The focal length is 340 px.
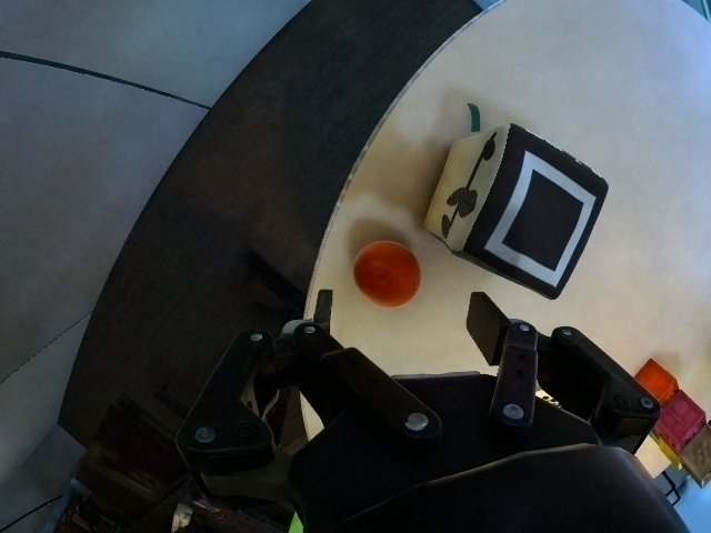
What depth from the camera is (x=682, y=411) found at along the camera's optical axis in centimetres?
23.9

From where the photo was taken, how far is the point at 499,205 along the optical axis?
15.3 centimetres

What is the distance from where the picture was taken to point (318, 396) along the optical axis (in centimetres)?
11.6

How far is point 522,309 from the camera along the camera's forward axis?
267mm

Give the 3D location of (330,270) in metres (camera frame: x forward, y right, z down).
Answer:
(0.251, -0.019, 0.003)

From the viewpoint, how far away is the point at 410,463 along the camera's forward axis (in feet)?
0.217

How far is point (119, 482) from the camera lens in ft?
1.331

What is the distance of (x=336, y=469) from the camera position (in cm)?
6.5

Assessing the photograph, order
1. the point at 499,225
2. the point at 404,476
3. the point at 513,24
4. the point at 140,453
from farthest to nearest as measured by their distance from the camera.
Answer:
the point at 140,453 > the point at 513,24 > the point at 499,225 > the point at 404,476

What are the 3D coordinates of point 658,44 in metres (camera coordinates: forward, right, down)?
(0.187, 0.308, -0.225)

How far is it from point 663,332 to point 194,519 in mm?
751

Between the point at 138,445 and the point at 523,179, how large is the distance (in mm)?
549

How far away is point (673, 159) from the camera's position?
0.225 meters

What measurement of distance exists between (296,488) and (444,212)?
0.574ft

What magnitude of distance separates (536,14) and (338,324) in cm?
30.4

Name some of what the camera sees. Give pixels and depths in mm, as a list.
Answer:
- black cube (493, 198): 152 mm
- magenta block (683, 423): 228 mm
- red orange fruit (389, 277): 199 mm

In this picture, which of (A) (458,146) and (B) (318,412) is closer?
(B) (318,412)

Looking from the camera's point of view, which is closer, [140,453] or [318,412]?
[318,412]
